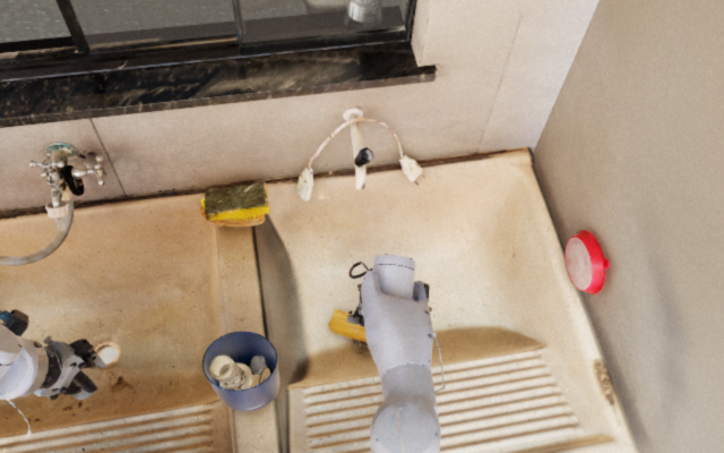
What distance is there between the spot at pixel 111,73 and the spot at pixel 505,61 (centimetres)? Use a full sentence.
In the real scene, the spot at pixel 111,73 and the spot at pixel 505,61 are separated by 66.1 cm, point to point.
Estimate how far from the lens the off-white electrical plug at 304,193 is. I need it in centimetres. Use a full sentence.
From the viewpoint of this photo, the off-white electrical plug at 304,193 is 133.5 cm away.
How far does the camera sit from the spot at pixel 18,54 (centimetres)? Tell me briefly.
The spot at pixel 18,54 sits 109.4 cm from the camera.
